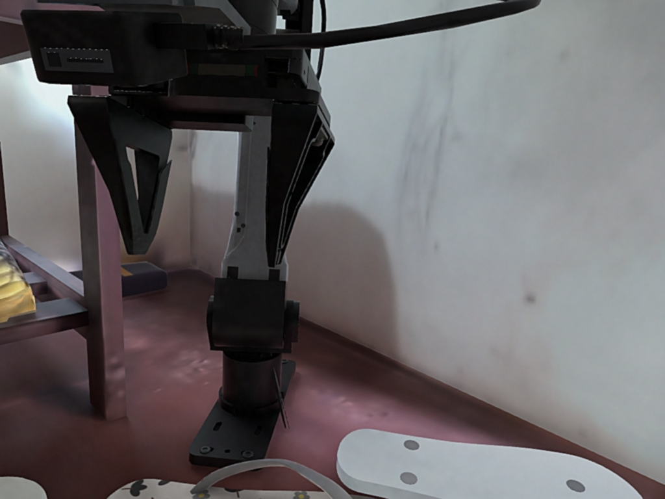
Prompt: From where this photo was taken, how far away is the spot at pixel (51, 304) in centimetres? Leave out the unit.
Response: 48.7

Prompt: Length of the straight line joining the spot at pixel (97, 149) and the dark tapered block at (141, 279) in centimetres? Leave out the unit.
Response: 66.1

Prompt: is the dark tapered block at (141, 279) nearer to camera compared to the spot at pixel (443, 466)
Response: no

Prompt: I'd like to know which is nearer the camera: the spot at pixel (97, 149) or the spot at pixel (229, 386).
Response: spot at pixel (97, 149)

